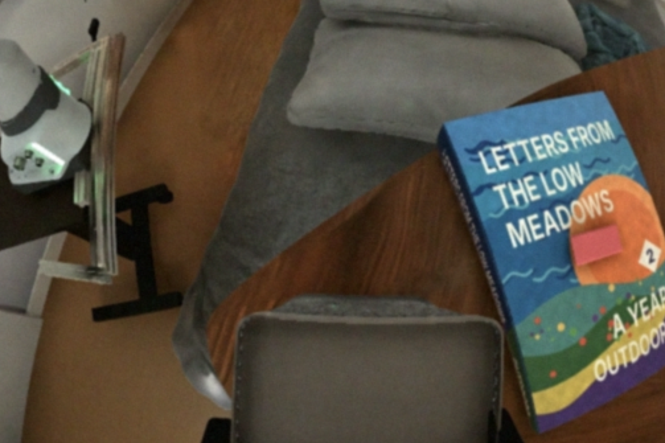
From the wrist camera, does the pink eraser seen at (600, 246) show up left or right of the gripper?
Right
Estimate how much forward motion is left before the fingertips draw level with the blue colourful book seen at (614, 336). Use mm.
83 millimetres
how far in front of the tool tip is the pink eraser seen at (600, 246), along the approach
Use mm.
110 millimetres
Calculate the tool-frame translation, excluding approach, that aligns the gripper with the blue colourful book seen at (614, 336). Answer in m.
Right 0.190 metres, down 0.055 metres
